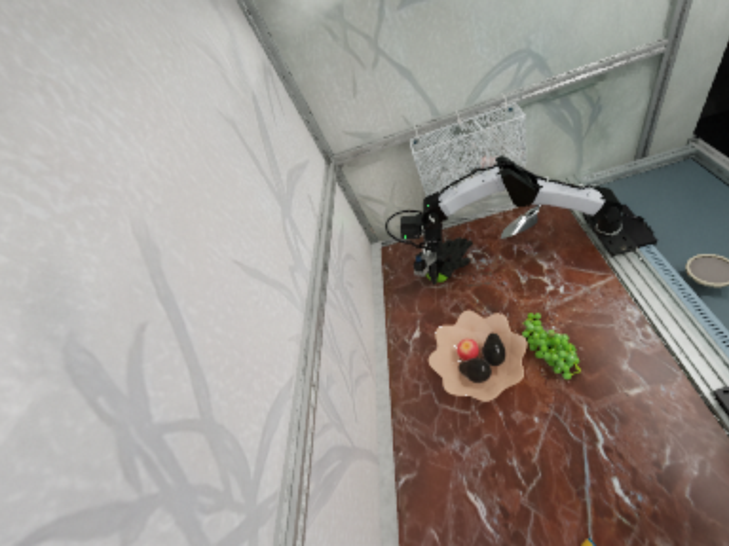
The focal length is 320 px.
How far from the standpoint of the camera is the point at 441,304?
3.332ft

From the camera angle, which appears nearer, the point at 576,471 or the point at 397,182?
the point at 576,471

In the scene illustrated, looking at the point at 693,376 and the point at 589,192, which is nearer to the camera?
the point at 693,376

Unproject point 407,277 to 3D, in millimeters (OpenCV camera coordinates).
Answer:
(162, 16, 1144)

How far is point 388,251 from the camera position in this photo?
1.27 m

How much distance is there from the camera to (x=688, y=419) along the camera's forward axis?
1.930 feet

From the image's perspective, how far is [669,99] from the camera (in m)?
0.92

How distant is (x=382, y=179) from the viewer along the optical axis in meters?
1.16

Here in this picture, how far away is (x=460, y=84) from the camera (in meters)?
0.92

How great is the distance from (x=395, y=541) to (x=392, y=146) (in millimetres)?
1071

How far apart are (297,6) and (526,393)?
43.41 inches

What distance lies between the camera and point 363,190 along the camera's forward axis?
1.20 meters

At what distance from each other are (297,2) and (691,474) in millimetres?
1332

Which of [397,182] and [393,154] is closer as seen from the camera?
[393,154]

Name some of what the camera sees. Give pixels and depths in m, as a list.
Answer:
- beige bowl [448, 368]: 0.845 m
- round disc [712, 275]: 0.713 m
- silver metal utensil [509, 230]: 1.065 m

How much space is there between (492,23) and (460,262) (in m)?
0.66

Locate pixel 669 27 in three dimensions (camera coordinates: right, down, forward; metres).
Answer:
(0.828, -0.668, 0.771)

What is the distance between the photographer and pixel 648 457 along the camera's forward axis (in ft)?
1.91
